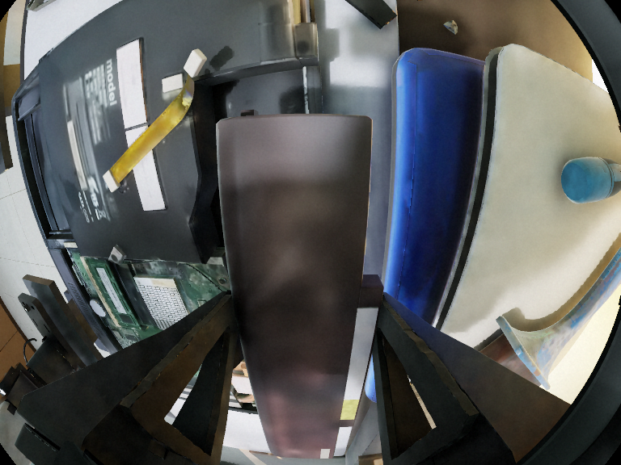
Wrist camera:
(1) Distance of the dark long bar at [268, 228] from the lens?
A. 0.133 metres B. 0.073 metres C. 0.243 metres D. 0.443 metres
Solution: B
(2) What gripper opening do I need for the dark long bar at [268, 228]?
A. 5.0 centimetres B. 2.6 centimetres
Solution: A
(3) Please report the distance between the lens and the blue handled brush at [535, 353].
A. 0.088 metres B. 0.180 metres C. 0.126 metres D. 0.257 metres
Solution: A
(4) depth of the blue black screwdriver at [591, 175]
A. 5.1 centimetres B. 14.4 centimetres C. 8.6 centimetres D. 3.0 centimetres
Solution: A
